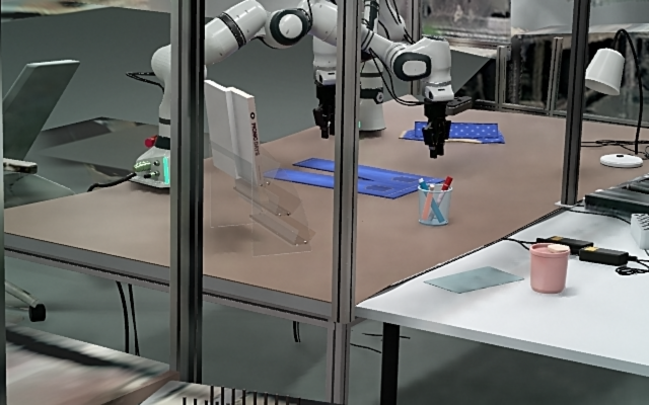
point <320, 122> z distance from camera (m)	5.37
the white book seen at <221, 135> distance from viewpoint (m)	4.46
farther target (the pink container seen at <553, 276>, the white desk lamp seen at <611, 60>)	white desk lamp
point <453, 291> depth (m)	4.10
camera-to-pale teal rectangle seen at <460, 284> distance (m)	4.15
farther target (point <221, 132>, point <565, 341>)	point <221, 132>
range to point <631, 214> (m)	4.83
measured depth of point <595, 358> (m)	3.67
